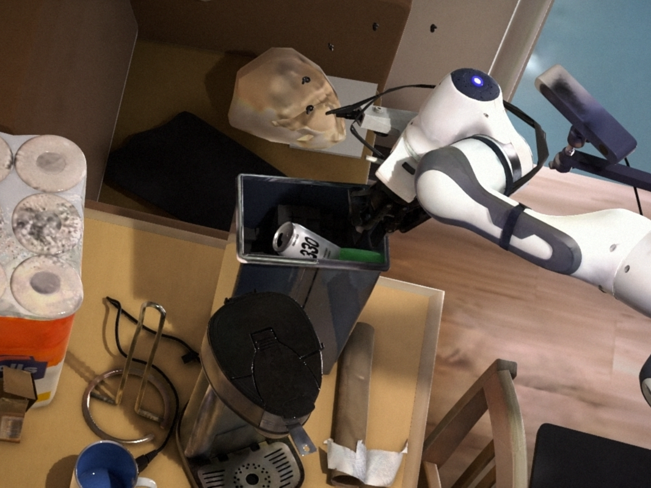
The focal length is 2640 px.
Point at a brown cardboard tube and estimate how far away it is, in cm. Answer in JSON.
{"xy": [349, 465], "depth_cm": 400.8}
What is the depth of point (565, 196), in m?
5.396
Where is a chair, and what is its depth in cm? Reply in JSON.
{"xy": [468, 411], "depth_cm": 419.8}
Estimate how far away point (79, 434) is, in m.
4.011
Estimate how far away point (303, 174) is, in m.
4.712
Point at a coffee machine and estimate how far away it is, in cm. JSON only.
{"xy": [253, 457], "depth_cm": 402.0}
